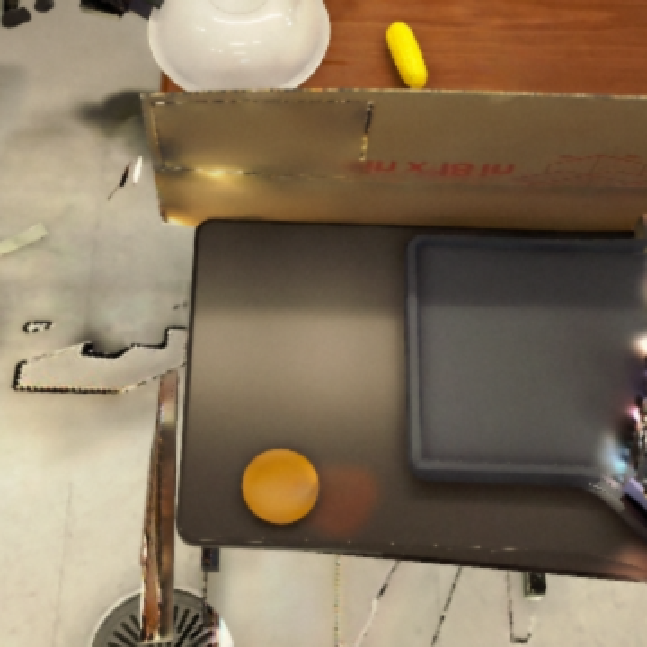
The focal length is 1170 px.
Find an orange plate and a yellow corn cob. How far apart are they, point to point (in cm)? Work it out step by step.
Orange plate: pixel (272, 498), depth ~ 121.6 cm
Yellow corn cob: pixel (414, 74), depth ~ 128.9 cm
Offset in the image plane ~ 48.5 cm
Depth offset = 128.9 - 121.6 = 7.3 cm
Straight-line distance = sqrt(offset in the image plane**2 + depth offset**2) = sqrt(48.5**2 + 7.3**2) = 49.0 cm
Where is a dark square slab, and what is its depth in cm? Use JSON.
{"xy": [561, 385], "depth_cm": 125.0}
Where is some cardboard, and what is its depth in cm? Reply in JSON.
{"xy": [236, 150], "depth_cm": 121.7}
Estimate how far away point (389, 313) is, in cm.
130.7
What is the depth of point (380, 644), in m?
1.81
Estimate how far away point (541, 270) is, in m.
1.31
